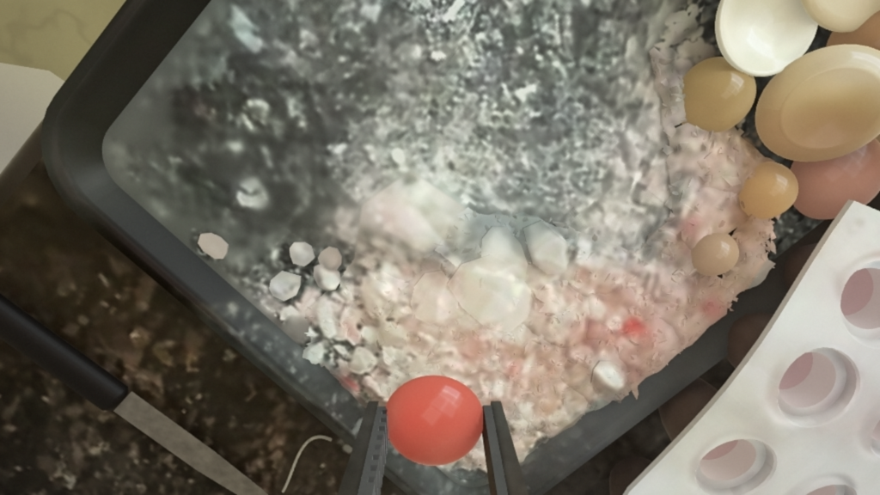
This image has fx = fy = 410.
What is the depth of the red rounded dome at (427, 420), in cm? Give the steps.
Physical size ~ 3.2 cm
Endpoints: (387, 424), (482, 416)
Size in pixels = sqrt((482 - 387)**2 + (424 - 416)**2) = 95 px
Depth = focal length * physical size / size in pixels = 410 * 3.2 / 95 = 13.8 cm
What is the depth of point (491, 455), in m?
0.120
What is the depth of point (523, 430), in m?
0.239
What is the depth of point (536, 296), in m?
0.218
